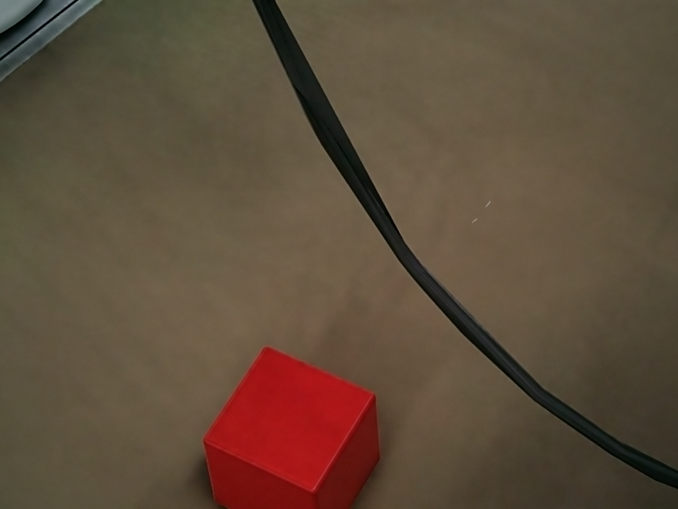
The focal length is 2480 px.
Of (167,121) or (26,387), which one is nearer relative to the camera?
(26,387)

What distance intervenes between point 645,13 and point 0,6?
289mm

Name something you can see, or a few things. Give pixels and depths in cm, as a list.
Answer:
- red cube [328,422]: 94.5 cm

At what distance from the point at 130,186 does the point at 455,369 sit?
0.17 metres

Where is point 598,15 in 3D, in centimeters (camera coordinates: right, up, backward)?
(11.7, 10.7, -111.8)

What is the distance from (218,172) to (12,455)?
16.0 centimetres

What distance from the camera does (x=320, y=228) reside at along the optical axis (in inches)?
41.67

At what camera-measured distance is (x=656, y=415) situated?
99.7cm

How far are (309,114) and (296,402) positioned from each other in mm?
287

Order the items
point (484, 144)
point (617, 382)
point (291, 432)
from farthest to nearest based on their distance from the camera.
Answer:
point (484, 144), point (617, 382), point (291, 432)

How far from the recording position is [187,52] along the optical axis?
1.12 meters

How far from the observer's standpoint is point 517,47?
111.0 cm

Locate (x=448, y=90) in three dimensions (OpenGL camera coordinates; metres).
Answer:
(0.048, 0.073, -1.098)

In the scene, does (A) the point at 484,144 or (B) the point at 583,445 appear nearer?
(B) the point at 583,445

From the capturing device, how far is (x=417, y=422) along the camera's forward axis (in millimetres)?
1001

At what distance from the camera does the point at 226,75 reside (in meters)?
1.11

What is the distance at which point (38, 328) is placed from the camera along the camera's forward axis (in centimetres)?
103.6

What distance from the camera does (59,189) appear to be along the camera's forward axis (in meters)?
1.08
